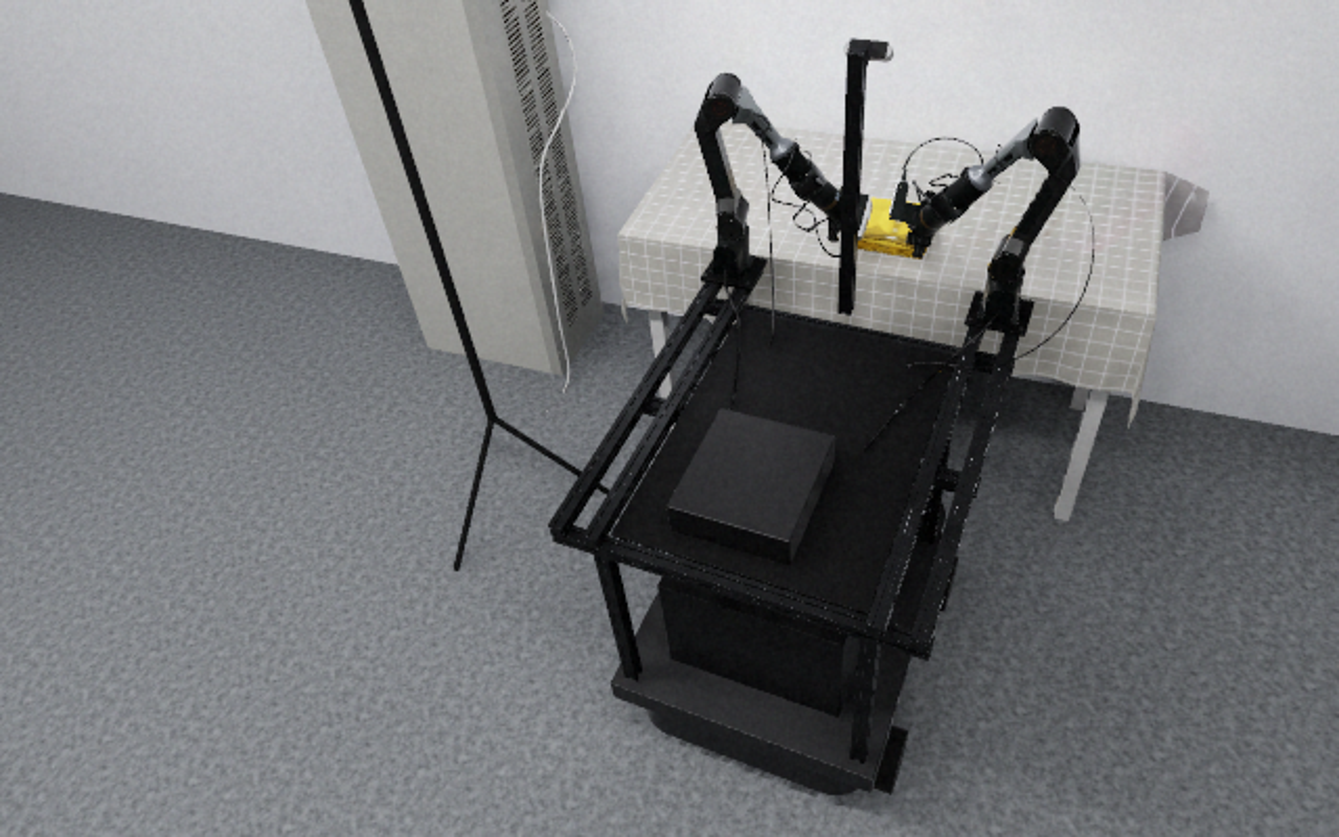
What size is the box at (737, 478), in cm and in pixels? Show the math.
Actual size ≈ 23.7 cm
Endpoints: (689, 464), (815, 502)
Size in pixels = sqrt((815 - 689)^2 + (502 - 464)^2) = 132 px
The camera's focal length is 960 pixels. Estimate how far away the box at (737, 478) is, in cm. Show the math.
Distance = focal length * actual size / size in pixels = 960 * 23.7 / 132 = 172.4 cm
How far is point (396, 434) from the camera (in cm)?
303.8
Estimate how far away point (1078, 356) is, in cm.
211.7
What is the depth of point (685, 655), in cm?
206.0
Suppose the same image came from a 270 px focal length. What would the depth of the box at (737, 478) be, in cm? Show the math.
Distance = focal length * actual size / size in pixels = 270 * 23.7 / 132 = 48.5 cm
